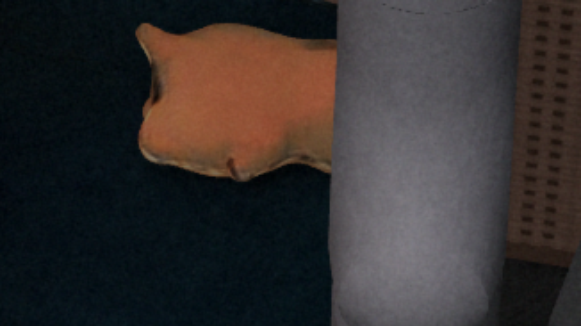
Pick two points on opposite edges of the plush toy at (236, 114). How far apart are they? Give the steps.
Physical size ≈ 12.2 cm
Opposite edges: (236, 23), (236, 179)
Size in the image = 179 - 23 = 156 px
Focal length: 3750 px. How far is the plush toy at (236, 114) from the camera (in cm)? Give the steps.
Distance from the camera = focal length × physical size / size in the image = 3750 × 12.2 / 156 = 293.3 cm
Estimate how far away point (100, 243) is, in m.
2.826
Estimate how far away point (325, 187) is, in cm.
285.0
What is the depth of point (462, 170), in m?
2.263
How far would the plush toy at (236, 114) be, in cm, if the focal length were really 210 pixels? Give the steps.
Distance from the camera = focal length × physical size / size in the image = 210 × 12.2 / 156 = 16.4 cm
